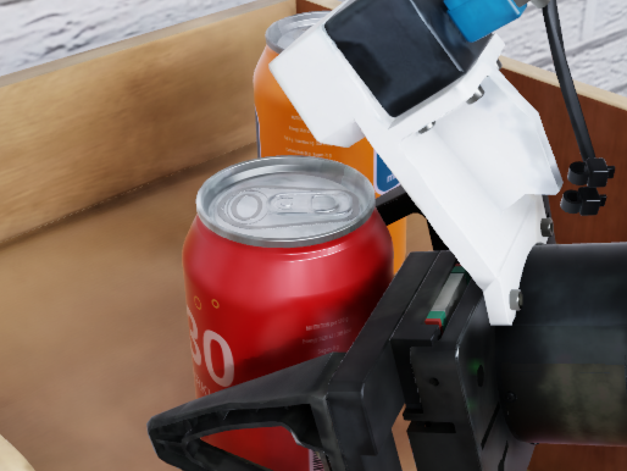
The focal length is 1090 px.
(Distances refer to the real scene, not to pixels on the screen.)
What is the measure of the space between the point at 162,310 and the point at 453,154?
226mm

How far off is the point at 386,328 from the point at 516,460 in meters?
0.063

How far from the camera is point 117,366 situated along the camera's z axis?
1.475 ft

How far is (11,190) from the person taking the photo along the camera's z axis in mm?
528

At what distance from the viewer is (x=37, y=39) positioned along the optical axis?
0.536m

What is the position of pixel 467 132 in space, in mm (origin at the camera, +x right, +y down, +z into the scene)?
(41, -27, 286)

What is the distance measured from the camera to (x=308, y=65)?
280 mm

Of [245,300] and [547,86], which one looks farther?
[547,86]

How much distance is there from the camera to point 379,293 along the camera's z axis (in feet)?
1.078

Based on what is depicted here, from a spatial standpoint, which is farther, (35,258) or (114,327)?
(35,258)

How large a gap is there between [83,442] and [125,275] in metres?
0.115

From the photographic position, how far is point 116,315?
1.579 ft

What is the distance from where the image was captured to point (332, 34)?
27.3 cm

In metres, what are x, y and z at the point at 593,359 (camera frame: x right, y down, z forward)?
(0.072, 0.032, 0.278)

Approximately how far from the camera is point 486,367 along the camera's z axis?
0.283 meters

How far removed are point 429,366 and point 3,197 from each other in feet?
1.038

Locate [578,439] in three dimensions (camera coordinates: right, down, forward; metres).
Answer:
(0.073, 0.056, 0.295)

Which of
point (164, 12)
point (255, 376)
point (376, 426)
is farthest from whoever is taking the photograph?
point (164, 12)

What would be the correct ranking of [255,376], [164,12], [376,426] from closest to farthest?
[376,426]
[255,376]
[164,12]

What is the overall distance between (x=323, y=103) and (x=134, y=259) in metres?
0.259

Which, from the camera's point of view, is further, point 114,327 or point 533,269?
point 114,327

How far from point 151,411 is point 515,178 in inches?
7.80

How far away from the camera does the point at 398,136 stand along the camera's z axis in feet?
0.903
